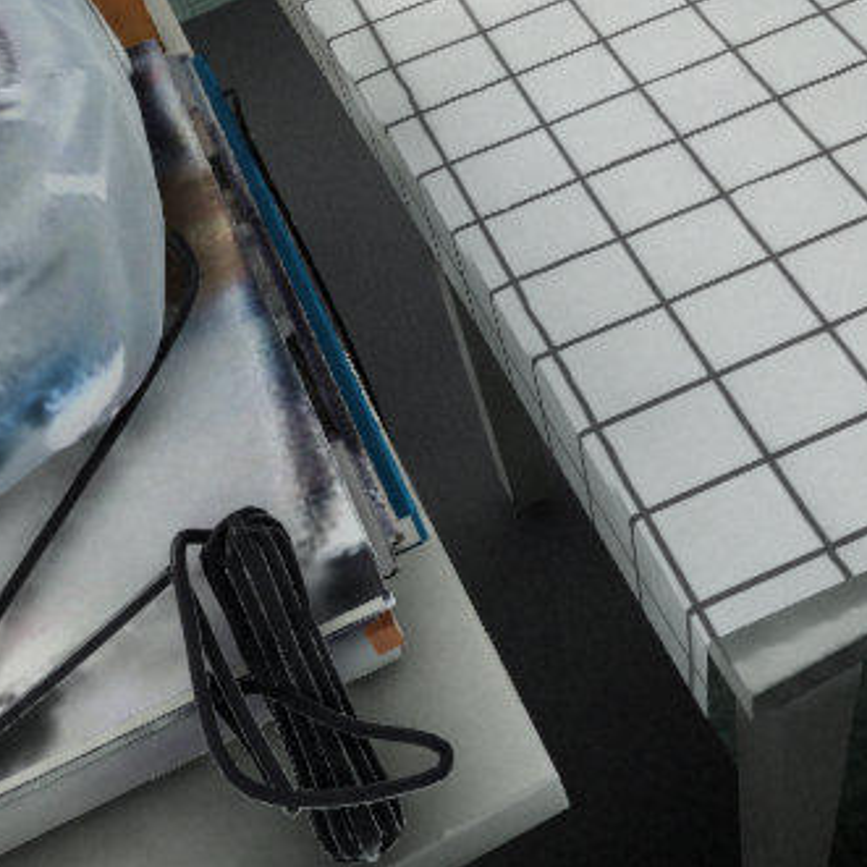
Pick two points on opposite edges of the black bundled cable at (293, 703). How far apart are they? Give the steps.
Actual size ≈ 10.9 cm
Edges: (170, 540), (397, 840)
Apparent size = √((397 − 170)² + (840 − 540)²) = 376 px
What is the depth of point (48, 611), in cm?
35.9
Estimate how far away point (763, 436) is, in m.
0.429
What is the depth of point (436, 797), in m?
0.372
